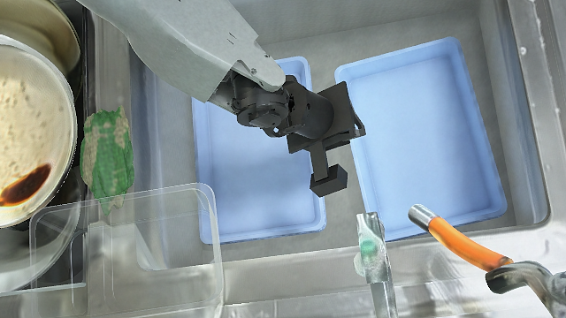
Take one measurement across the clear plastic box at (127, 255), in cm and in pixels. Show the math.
True size ≈ 22.5 cm
Edge pixels: (30, 270), (220, 242)
Apparent size = √((220 − 30)² + (270 − 242)²) = 192 px
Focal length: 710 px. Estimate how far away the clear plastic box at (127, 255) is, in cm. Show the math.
Distance = focal length × true size / apparent size = 710 × 22.5 / 192 = 83.2 cm
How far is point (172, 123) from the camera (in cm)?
110.0
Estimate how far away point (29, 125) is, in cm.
100.0
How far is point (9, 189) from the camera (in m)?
0.99
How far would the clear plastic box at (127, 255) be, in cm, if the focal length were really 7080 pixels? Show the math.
Distance = focal length × true size / apparent size = 7080 × 22.5 / 192 = 829.7 cm
